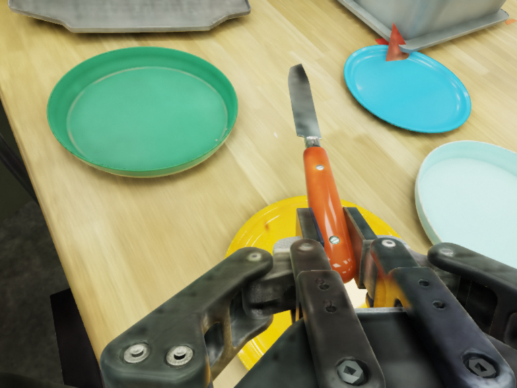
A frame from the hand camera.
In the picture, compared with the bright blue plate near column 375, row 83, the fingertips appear lower.
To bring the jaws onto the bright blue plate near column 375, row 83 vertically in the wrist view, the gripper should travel 5.7 cm up.
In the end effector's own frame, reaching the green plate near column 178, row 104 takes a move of 12.9 cm to the left, 3.7 cm up and 24.3 cm forward.
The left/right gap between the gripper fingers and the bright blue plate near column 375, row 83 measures 11.9 cm to the right.
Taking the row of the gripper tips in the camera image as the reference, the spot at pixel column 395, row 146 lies above it.
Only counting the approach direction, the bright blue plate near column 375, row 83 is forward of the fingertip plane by 32.5 cm.
